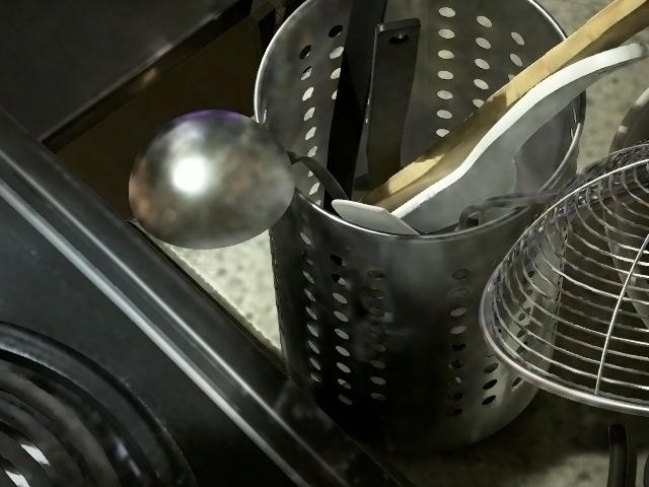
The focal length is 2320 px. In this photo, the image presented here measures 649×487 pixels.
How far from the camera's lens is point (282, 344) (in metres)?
0.96

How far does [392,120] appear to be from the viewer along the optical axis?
0.86 metres

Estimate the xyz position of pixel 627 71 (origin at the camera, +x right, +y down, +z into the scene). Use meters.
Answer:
(0.136, -0.077, 1.044)

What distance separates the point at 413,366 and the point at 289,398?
5.2cm

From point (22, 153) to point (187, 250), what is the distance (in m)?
0.09

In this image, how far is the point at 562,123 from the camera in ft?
2.88

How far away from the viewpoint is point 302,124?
2.988 feet

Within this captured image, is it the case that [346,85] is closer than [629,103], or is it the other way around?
[346,85]

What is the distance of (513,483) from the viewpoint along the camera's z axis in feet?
3.11

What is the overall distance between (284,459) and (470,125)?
0.494 feet

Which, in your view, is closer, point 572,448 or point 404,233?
point 404,233

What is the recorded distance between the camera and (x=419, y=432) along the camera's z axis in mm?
935

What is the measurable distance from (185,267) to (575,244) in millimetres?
169

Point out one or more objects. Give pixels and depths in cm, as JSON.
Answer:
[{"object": "ladle", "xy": [195, 185], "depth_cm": 77.8}, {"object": "metal wire skimmer", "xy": [603, 167], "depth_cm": 68.7}, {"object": "white spatula", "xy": [491, 167], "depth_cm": 86.1}]

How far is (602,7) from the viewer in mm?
1062

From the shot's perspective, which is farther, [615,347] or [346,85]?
[615,347]

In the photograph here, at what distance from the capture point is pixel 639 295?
0.90 metres

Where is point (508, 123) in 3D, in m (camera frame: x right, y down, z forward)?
(0.065, -0.043, 0.825)
